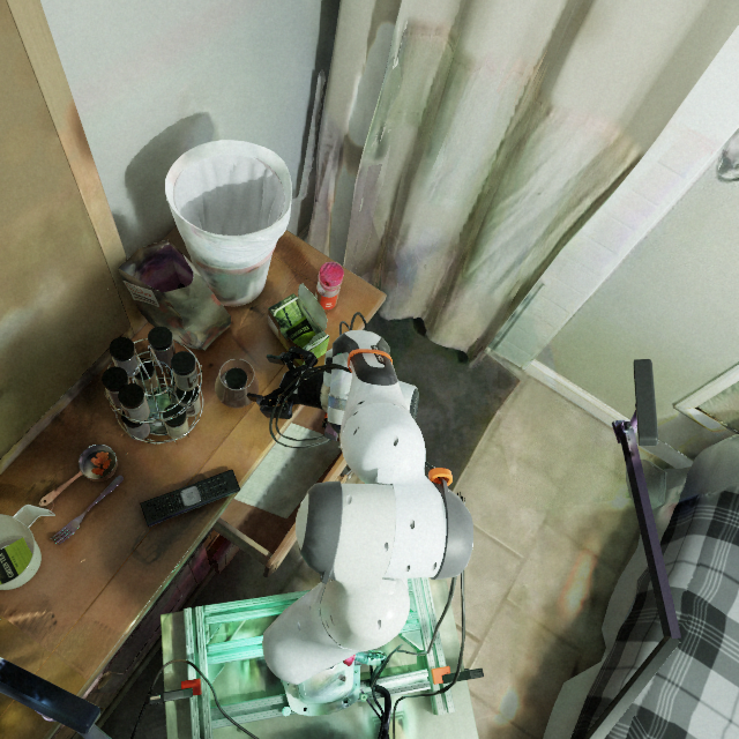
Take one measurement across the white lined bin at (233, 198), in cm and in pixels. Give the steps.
Physical size: about 31.6 cm
Edge pixels: (209, 142), (266, 279)
Apparent size = sqrt((266 - 209)^2 + (279 - 142)^2) = 148 px
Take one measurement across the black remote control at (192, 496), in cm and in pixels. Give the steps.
Physical size: about 19.0 cm
Edge pixels: (143, 515), (236, 480)
Apparent size = sqrt((236 - 143)^2 + (515 - 480)^2) = 99 px
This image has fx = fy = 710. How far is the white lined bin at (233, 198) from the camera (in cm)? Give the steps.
Distance from the camera = focal length * physical size / apparent size = 710 * 31.6 / 148 = 151.6 cm
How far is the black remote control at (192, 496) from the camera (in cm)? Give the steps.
Distance from the camera = focal length * physical size / apparent size = 710 * 19.0 / 99 = 136.3 cm
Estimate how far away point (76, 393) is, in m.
1.476
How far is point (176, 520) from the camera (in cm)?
141.3
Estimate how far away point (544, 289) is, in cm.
228.8
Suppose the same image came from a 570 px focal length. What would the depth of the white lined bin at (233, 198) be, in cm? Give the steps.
Distance from the camera = focal length * physical size / apparent size = 570 * 31.6 / 148 = 121.7 cm
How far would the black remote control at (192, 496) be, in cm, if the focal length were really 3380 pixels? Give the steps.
Distance from the camera = focal length * physical size / apparent size = 3380 * 19.0 / 99 = 648.7 cm
